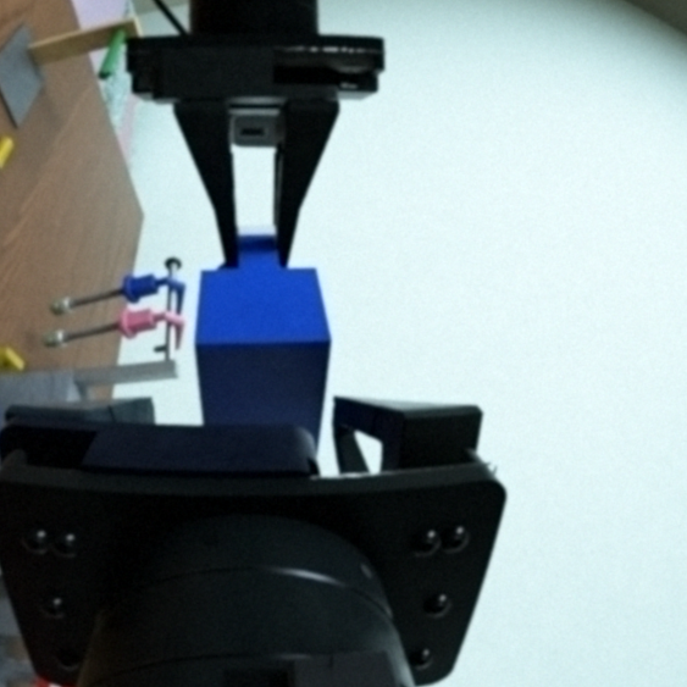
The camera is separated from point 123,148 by forty-three inches.
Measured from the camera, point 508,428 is twenty-nine inches away.
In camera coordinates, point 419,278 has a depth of thirty-six inches.
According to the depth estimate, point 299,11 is seven inches from the camera.
